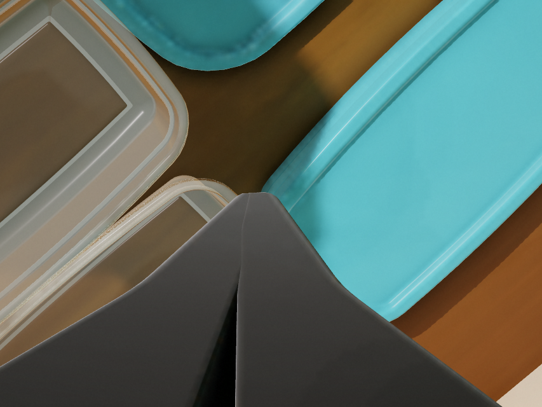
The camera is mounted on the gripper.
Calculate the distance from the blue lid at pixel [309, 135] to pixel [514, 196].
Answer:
3.3 inches
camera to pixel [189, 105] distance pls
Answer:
11.0 inches
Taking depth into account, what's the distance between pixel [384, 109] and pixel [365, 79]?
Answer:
0.7 inches
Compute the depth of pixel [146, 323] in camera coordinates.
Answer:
1.9 inches
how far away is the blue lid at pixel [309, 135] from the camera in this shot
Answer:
11.5 inches
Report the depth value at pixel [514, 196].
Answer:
11.7 inches
